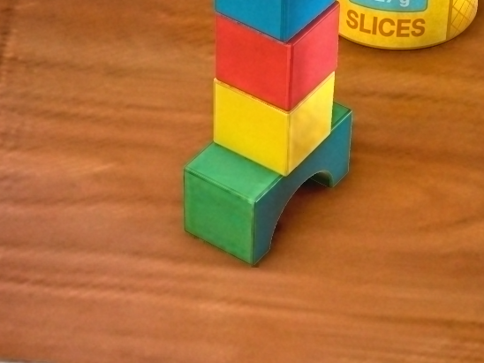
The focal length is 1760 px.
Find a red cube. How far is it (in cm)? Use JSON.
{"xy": [272, 77], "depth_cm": 57.0}
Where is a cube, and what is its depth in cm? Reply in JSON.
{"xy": [245, 135], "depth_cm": 59.5}
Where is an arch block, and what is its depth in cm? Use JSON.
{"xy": [218, 179], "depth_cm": 59.3}
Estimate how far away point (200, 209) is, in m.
0.60
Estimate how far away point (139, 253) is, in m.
0.61
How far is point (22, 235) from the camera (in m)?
0.61
